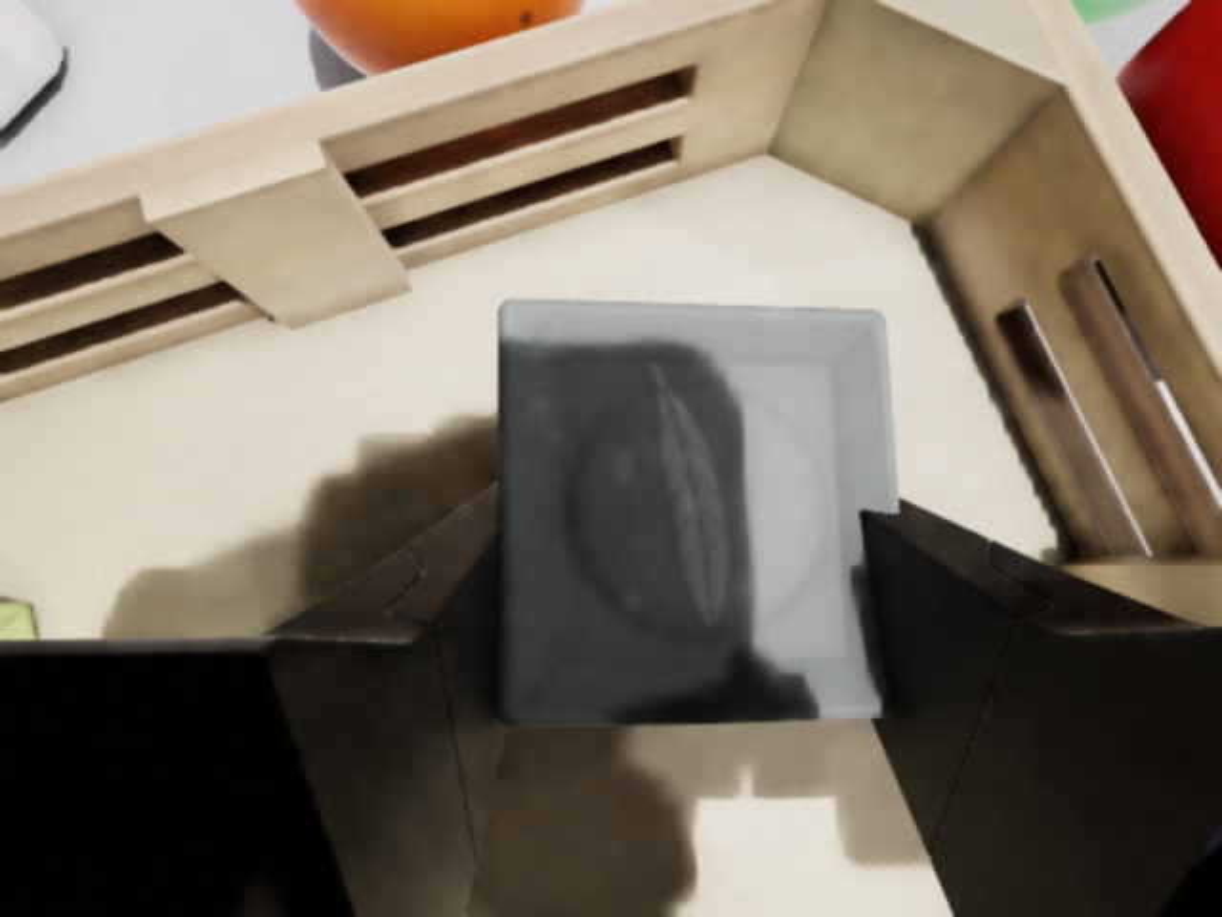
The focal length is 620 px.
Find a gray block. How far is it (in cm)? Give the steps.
Position in the image: (661, 581)
Edge pixels: (697, 304), (697, 724)
Apparent size = 724 - 304 = 420 px
Actual size ≈ 5.5 cm
Depth = focal length × actual size / apparent size = 620 × 5.5 / 420 = 8.1 cm
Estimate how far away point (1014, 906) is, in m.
0.062
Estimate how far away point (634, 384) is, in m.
0.087
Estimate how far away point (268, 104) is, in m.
0.165
